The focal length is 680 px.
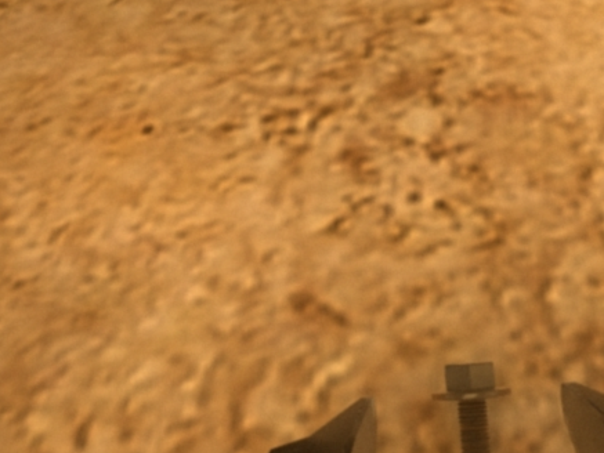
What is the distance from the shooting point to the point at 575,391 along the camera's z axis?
0.115m

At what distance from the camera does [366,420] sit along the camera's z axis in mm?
118

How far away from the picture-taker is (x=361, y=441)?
0.108m

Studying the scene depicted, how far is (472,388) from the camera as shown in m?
0.151
